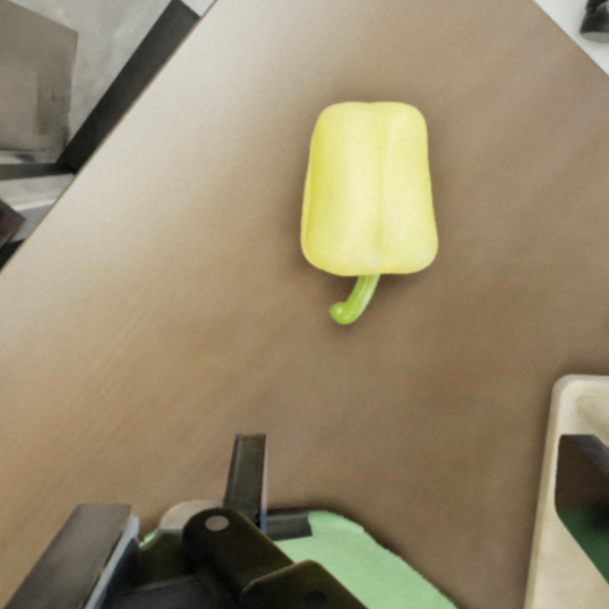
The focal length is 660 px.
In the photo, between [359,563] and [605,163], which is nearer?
[605,163]

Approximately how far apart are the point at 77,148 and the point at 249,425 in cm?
71.7

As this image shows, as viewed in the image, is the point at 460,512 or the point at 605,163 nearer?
the point at 605,163

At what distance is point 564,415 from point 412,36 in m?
0.157

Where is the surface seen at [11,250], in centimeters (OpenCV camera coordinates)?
(-40.7, -7.5, 90.4)

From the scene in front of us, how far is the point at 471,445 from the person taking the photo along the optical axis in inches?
10.79

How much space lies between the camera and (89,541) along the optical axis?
10.1 cm

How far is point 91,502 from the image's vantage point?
10.86 inches

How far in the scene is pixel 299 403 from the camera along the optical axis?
26.8 centimetres

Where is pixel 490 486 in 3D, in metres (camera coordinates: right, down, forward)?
(0.078, 0.076, 0.278)

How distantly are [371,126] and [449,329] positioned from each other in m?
0.093

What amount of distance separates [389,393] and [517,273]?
2.73 inches

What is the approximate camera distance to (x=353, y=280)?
0.844ft

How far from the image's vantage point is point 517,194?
0.824 ft

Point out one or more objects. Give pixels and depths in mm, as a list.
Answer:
- yellow bell pepper [351, 215]: 209 mm
- grey chair [598, 25]: 851 mm

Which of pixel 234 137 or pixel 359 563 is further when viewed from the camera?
pixel 359 563

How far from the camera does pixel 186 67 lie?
0.780 ft

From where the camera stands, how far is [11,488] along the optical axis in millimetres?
274
